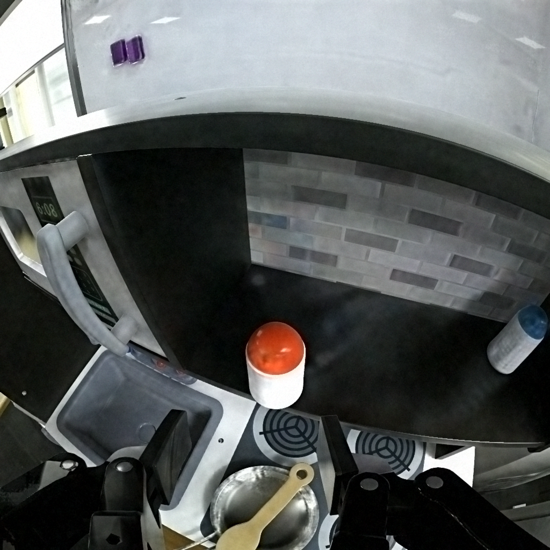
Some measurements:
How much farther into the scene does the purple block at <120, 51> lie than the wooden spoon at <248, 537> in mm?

about 143 millimetres

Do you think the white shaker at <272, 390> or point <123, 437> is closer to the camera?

the white shaker at <272, 390>

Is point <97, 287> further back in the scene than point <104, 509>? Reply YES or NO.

YES

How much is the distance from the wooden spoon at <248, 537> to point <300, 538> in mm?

about 61 millimetres

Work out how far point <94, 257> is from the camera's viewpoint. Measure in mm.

about 125 millimetres

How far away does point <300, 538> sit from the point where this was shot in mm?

about 202 millimetres

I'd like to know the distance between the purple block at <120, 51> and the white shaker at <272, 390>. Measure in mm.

about 616 millimetres

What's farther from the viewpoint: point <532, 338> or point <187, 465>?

point <187, 465>

